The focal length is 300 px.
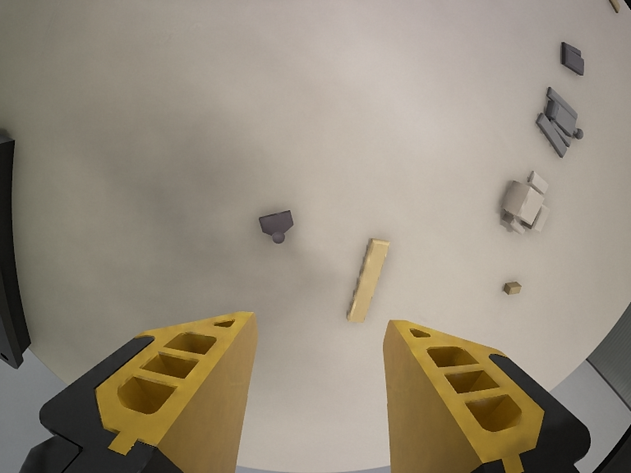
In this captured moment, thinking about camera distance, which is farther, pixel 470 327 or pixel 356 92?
pixel 470 327

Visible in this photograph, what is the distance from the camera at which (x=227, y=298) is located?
157 millimetres

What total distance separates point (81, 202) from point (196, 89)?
9.1 centimetres

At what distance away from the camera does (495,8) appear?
4.13 inches

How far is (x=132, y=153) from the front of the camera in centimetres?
12.2

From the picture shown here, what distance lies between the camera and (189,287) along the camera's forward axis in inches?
6.02

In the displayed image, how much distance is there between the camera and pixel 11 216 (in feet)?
0.404

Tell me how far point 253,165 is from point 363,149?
5.2 centimetres

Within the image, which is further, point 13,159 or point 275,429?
point 275,429

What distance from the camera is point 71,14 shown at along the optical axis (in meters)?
0.086

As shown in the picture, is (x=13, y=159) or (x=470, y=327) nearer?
(x=13, y=159)

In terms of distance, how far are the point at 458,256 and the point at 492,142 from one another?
6.9cm

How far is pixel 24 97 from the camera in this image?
0.322ft

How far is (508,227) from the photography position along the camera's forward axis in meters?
0.156

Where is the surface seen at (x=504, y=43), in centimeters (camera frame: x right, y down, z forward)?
(10.3, -10.5, 11.3)

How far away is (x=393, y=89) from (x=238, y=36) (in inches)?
2.94

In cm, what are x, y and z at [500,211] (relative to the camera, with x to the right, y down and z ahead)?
(11.0, -1.5, 15.1)
